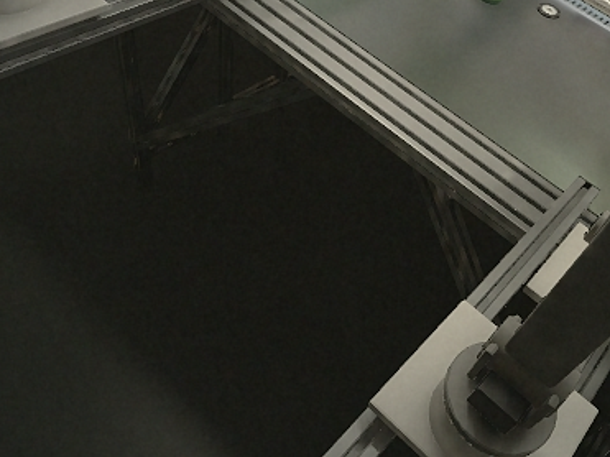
The estimated depth of pixel (x=520, y=56) from the camera is 82.4 cm.
Looking through the camera, pixel (x=436, y=403) is about 43.0 cm away.
Pixel (x=543, y=106) and pixel (x=436, y=403) are 49.9 cm apart.
The distance from the camera to pixel (x=543, y=106) is 76.3 cm.
The camera sees pixel (x=517, y=143) at a depth of 71.3 cm.
As for pixel (x=127, y=73) and pixel (x=166, y=145), the farther away is pixel (x=166, y=145).
